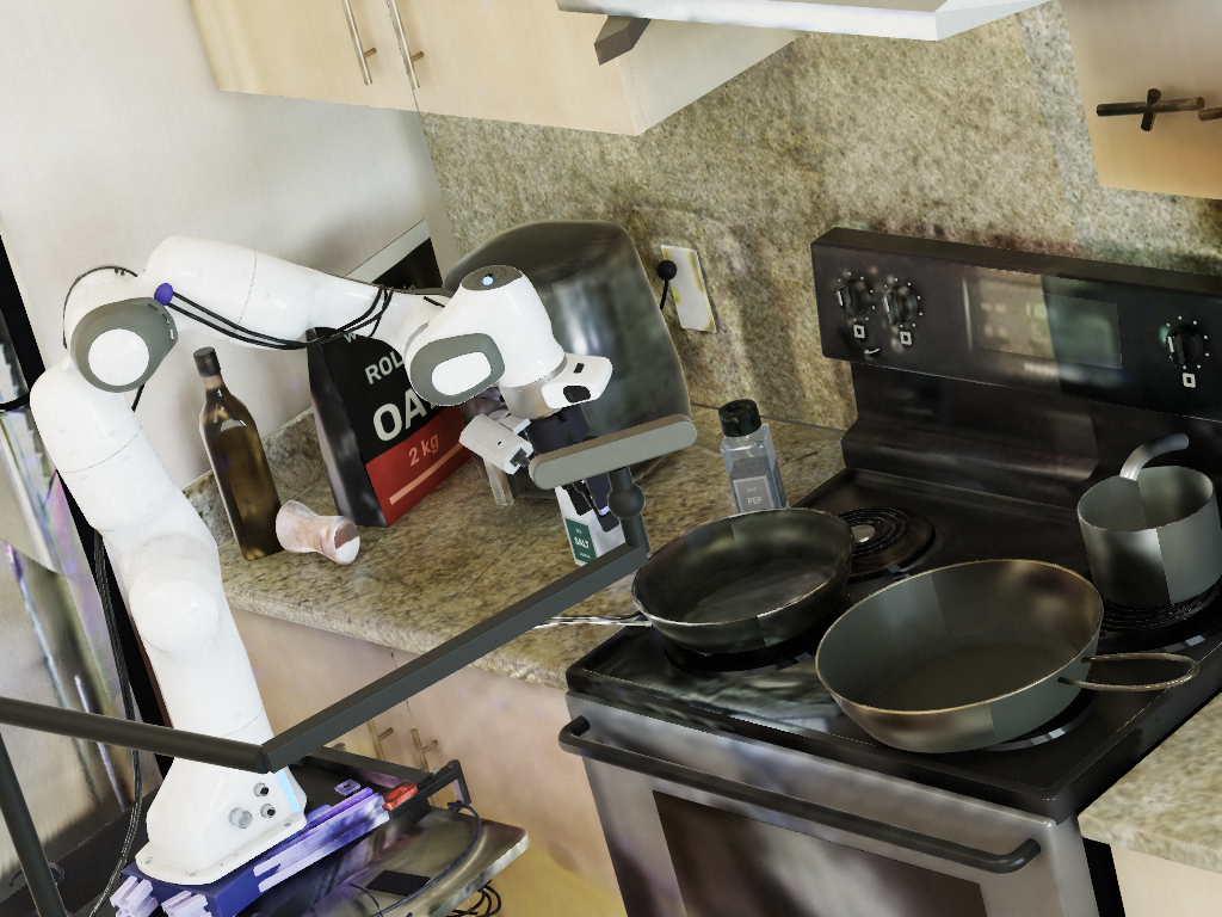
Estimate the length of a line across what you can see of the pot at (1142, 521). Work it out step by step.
Real size ≈ 19.1 cm
Opposite edges: (1134, 451), (1169, 603)
Size in pixels = sqrt((1169 - 1134)^2 + (603 - 451)^2) = 156 px
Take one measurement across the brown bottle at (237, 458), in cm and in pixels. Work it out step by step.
Real size ≈ 26.7 cm
Opposite edges: (211, 376), (269, 554)
Size in pixels = sqrt((269 - 211)^2 + (554 - 376)^2) = 187 px
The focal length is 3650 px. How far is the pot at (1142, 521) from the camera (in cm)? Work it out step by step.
Depth = focal length * real size / size in pixels = 3650 * 19.1 / 156 = 446.9 cm
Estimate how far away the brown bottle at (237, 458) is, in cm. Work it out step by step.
Depth = focal length * real size / size in pixels = 3650 * 26.7 / 187 = 521.1 cm
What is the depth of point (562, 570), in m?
4.755
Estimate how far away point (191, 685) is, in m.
4.340
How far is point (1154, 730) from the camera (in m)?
4.027
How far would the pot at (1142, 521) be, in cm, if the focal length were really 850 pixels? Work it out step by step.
Depth = focal length * real size / size in pixels = 850 * 19.1 / 156 = 104.1 cm
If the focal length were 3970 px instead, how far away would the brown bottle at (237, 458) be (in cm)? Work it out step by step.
Depth = focal length * real size / size in pixels = 3970 * 26.7 / 187 = 566.8 cm
